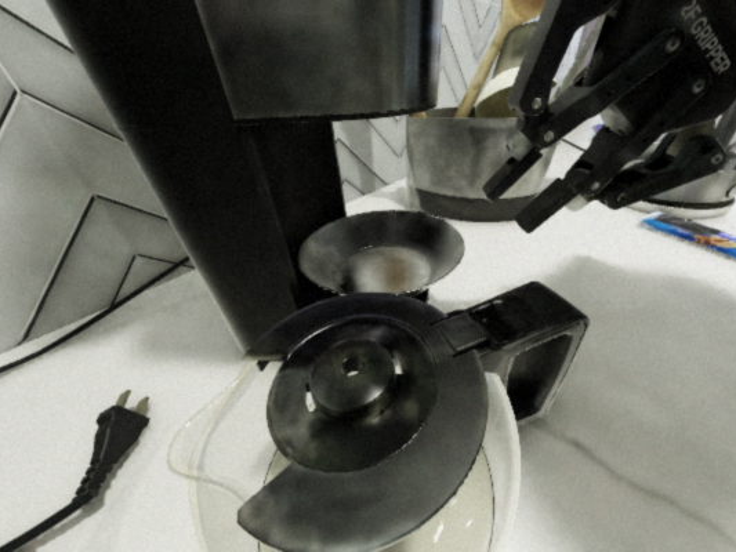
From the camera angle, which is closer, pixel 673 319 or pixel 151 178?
pixel 151 178

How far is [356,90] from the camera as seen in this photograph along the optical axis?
11.3 cm

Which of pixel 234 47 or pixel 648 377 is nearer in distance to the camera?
pixel 234 47

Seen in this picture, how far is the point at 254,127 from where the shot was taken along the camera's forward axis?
0.202 m

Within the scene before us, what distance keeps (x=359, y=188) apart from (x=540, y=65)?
0.407 meters

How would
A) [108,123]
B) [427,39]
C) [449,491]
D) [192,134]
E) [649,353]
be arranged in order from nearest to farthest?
[449,491]
[427,39]
[192,134]
[649,353]
[108,123]

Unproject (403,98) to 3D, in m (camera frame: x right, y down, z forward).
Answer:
(0.017, -0.074, 0.117)

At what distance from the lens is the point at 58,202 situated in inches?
11.13

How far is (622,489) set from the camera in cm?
13.5

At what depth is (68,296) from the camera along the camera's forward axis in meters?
0.310

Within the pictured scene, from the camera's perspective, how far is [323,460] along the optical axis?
0.271 ft

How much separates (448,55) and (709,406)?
67.0cm

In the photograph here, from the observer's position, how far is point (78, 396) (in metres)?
0.241

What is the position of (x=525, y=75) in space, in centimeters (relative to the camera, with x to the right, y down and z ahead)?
(8.4, -10.5, 13.8)

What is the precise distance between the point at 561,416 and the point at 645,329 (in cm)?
12.5

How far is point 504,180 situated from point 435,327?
0.109m

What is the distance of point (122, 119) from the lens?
0.143m
